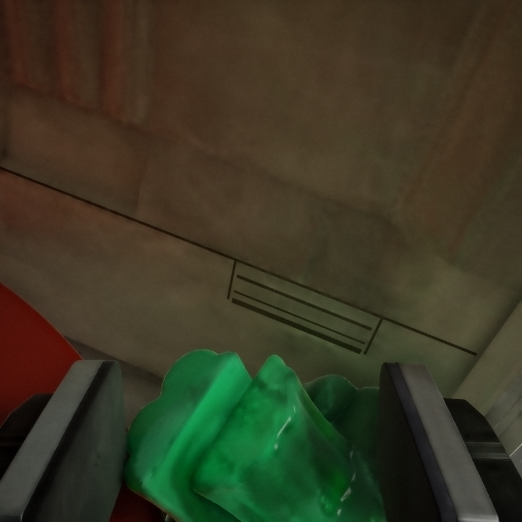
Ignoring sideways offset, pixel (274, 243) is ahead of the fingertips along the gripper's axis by 3.6 centimeters.
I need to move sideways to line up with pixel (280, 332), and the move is 0.7 centimeters right.
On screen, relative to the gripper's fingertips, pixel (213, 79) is higher.
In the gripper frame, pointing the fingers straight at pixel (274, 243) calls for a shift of 0.5 centimeters right and 1.8 centimeters up.
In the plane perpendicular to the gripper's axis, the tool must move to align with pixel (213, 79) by 0.7 centimeters left and 5.2 centimeters up.
